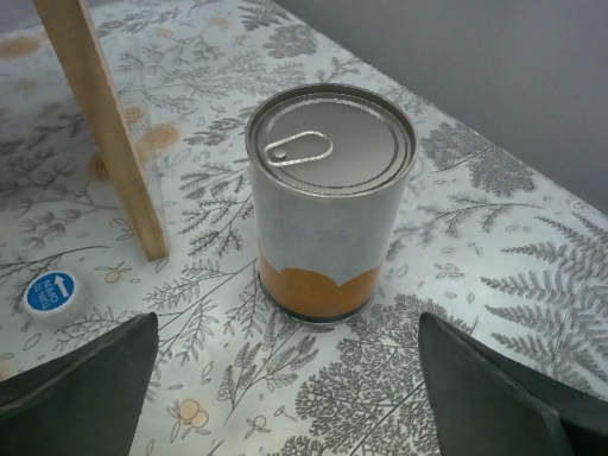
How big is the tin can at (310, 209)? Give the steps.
True size ~ 12.9 cm
Edge pixels: (280, 314), (348, 84)
Apparent size = sqrt((348 - 280)**2 + (314 - 84)**2) = 240 px
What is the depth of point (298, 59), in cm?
43.2
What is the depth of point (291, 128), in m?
0.205
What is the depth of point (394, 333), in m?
0.260
